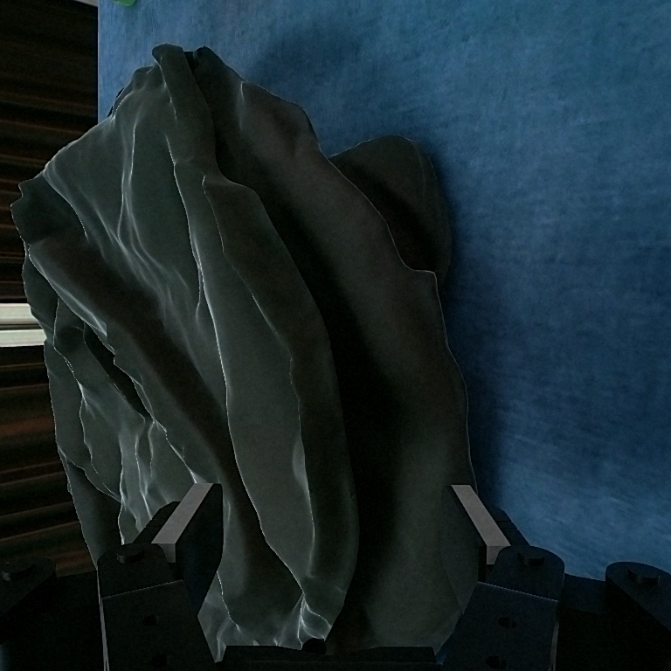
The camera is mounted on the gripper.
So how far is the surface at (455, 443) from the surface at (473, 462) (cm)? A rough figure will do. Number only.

3

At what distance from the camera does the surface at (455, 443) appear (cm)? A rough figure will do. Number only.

17

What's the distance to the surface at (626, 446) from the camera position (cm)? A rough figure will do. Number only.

15

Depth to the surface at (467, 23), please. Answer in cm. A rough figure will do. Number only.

19

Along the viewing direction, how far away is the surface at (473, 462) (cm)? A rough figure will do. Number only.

19

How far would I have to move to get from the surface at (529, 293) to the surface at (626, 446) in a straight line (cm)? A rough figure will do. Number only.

5

